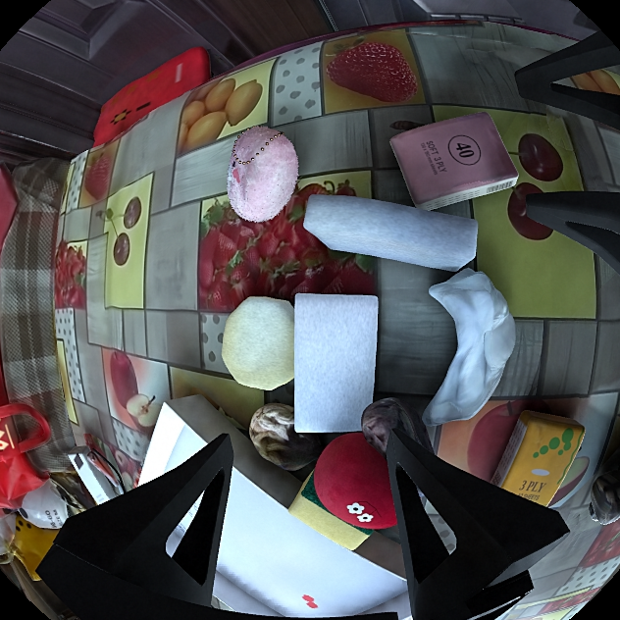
[INFO] the crumpled white cloth at pixel (489,339) depth: 12.9 centimetres
[INFO] camera depth of the spot at (145,328): 26.9 centimetres
[INFO] sensor-to-spot at (469,130) distance: 12.8 centimetres
[INFO] direct distance the white rectangular block at pixel (322,372)–the spot at (581,289): 19.1 centimetres
[INFO] distance from camera to the pink plush pendant at pixel (249,189): 16.2 centimetres
[INFO] distance from the yellow tissue pack at pixel (543,465) to the crumpled white cloth at pixel (489,339): 10.4 centimetres
